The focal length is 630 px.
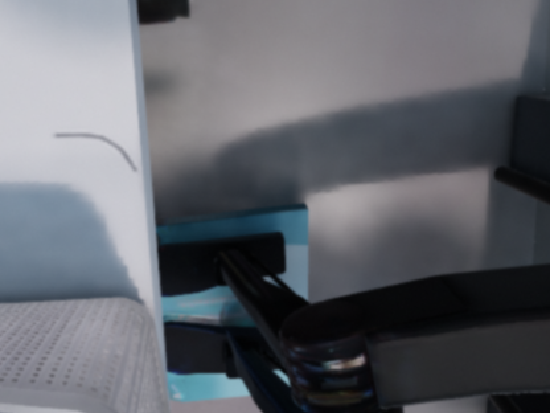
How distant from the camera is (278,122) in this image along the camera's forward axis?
3.474 ft

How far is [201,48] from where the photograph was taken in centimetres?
102.2

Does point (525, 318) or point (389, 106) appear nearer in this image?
point (525, 318)

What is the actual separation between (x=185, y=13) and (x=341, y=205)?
40.9cm

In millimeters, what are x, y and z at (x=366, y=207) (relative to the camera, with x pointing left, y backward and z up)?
(-156, -1103, -2)

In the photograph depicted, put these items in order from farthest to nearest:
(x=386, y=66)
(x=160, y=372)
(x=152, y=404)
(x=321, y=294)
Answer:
1. (x=321, y=294)
2. (x=386, y=66)
3. (x=160, y=372)
4. (x=152, y=404)

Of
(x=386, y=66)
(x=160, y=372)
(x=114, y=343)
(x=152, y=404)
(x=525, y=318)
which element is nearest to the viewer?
(x=114, y=343)

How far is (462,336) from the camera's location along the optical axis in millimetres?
566

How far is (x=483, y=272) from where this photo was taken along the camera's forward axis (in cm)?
66.6

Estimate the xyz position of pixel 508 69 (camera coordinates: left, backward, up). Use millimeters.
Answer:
(-374, -1067, 220)

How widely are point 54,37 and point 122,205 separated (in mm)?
84

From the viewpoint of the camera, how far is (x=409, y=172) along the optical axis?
109.5 cm

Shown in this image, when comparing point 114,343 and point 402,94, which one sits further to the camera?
point 402,94

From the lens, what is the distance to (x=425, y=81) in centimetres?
106.2

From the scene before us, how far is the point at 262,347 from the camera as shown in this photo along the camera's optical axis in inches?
41.32

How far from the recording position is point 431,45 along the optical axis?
41.32 inches

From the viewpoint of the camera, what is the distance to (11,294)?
31.2 cm

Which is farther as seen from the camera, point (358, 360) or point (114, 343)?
point (358, 360)

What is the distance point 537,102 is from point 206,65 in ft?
1.685

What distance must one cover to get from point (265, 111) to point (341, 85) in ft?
0.431

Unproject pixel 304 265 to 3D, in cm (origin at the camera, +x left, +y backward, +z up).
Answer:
(-4.9, -107.6, -10.0)

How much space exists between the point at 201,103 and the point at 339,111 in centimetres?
22.8

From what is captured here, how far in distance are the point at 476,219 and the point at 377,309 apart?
56.5 cm
